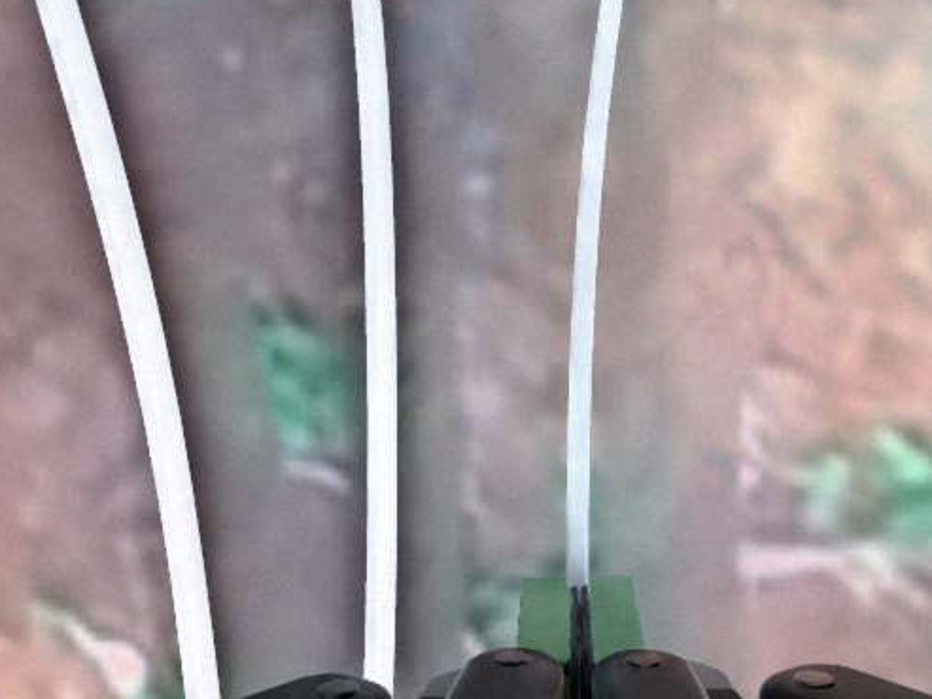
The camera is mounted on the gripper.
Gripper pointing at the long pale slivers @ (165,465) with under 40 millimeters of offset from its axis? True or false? false
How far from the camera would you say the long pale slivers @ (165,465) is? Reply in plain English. The depth is 222 millimeters.
